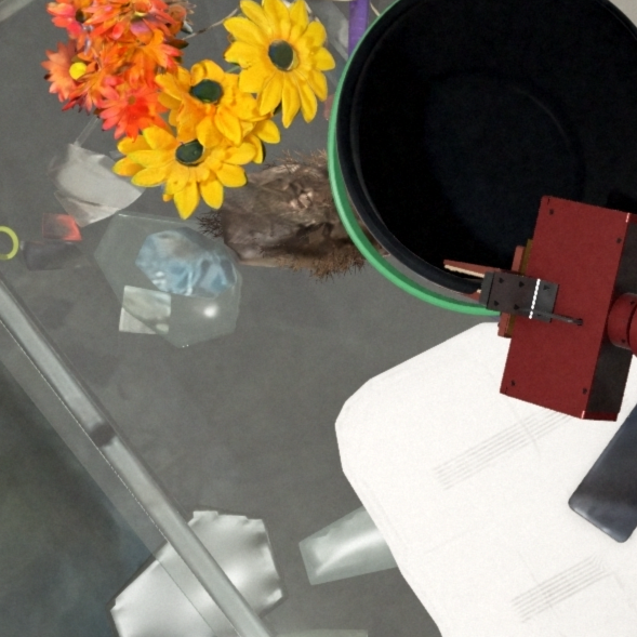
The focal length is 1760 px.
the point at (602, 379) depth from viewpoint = 1.2 m
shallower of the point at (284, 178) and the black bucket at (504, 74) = The black bucket at (504, 74)
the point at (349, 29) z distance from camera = 1.9 m
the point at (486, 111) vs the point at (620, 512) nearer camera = The point at (486, 111)
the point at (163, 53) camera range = 1.7 m
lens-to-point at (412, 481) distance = 1.8 m
